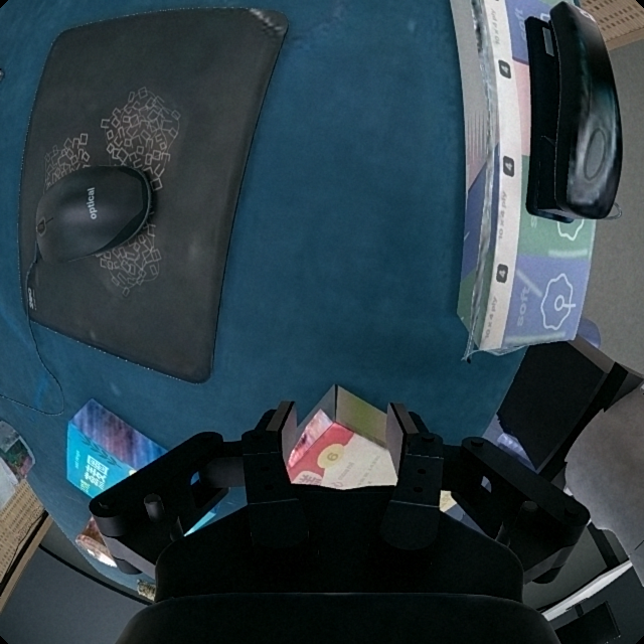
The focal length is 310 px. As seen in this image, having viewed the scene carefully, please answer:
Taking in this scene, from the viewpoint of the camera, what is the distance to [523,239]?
133 mm

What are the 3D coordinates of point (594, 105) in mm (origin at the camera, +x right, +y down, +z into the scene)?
(112, -89, 68)

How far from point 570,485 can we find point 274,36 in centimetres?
50.4

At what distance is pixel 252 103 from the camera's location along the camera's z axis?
0.498ft

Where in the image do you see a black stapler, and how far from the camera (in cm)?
(581, 149), 8.0 cm

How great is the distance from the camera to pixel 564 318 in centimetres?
14.9

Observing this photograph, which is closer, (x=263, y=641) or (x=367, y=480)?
(x=263, y=641)

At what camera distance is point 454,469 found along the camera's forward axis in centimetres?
9.6

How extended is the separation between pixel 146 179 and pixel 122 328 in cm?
11.9

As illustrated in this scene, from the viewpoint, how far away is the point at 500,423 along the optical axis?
449 mm

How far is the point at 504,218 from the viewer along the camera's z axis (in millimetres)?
130

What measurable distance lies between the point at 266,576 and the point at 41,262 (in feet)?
0.980

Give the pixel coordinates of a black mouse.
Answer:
(64,230)

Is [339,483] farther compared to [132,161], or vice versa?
[339,483]

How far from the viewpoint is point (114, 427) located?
24.4cm

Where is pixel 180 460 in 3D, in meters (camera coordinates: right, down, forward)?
(-0.046, 0.045, 0.087)

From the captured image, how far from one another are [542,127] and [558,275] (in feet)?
0.269

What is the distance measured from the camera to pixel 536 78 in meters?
0.094
